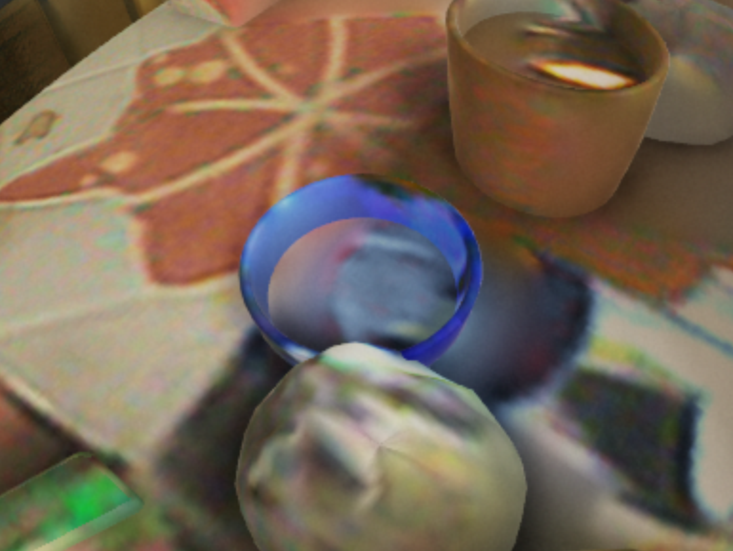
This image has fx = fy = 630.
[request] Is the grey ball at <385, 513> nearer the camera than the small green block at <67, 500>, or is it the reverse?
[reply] The grey ball
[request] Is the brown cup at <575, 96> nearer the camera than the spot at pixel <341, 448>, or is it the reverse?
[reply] The spot at pixel <341, 448>
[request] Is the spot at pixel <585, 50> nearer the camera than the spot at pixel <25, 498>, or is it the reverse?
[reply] The spot at pixel <25, 498>
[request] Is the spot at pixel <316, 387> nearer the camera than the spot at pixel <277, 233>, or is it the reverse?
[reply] The spot at pixel <316, 387>
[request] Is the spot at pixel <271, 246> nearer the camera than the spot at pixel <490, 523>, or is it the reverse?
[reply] The spot at pixel <490, 523>
